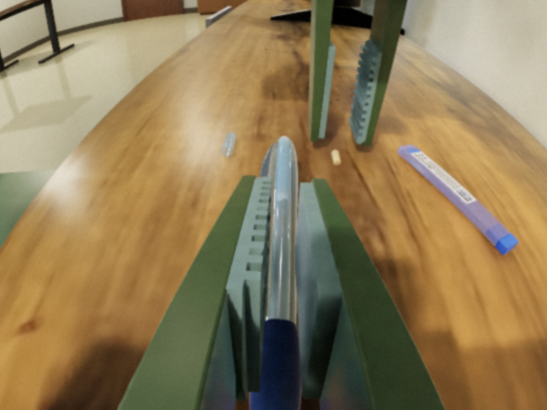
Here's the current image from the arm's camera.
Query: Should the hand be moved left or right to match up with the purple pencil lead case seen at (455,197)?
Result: Should be right.
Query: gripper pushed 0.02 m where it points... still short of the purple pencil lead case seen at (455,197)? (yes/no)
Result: yes
